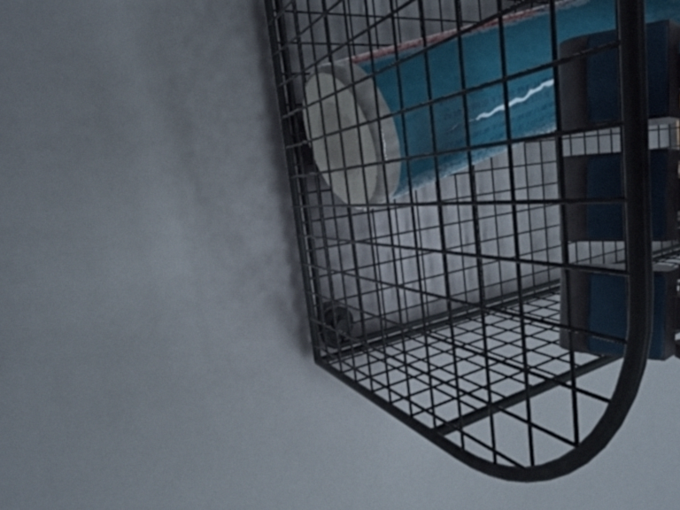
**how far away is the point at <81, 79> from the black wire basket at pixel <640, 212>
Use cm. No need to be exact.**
19 cm

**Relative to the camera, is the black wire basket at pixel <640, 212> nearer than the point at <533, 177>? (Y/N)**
Y

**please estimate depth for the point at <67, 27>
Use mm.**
Around 186 mm.

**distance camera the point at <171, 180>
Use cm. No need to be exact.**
The depth is 21 cm.

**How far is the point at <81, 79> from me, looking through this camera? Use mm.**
Estimated at 189 mm.

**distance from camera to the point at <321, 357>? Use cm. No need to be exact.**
I'd estimate 23 cm.

